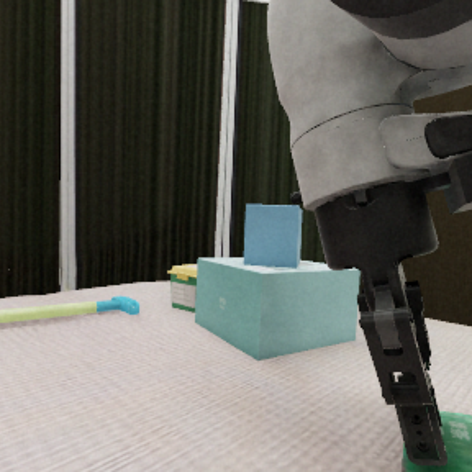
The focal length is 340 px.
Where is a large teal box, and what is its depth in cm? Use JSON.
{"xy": [259, 305], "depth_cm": 36.9}
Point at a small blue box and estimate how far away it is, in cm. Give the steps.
Location: (267, 225)
Opposite edges: (271, 266), (274, 204)
Size in pixels = sqrt((274 - 271)^2 + (266 - 204)^2) = 62 px
True size ≈ 7.9 cm
Distance = focal length * true size / size in pixels = 340 * 7.9 / 62 = 43.3 cm
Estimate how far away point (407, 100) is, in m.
0.220
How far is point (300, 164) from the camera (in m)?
0.240
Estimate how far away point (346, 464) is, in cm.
21.1
